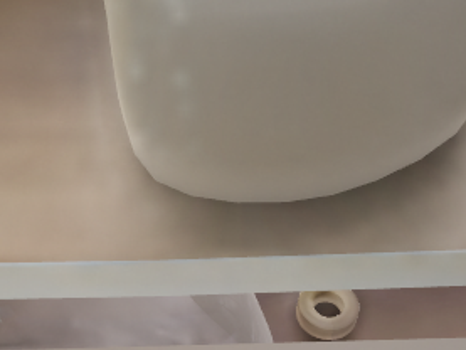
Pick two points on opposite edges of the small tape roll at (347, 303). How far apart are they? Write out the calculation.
True size ≈ 5.3 cm
Edge pixels: (296, 314), (358, 314)
Apparent size = 358 - 296 = 62 px
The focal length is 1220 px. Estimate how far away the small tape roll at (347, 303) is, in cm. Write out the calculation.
Distance from the camera = focal length * true size / apparent size = 1220 * 5.3 / 62 = 104.3 cm
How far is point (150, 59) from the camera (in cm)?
69.8
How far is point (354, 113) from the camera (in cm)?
69.7
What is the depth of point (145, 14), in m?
0.69
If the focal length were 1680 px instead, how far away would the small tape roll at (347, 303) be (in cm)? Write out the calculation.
Distance from the camera = focal length * true size / apparent size = 1680 * 5.3 / 62 = 143.6 cm
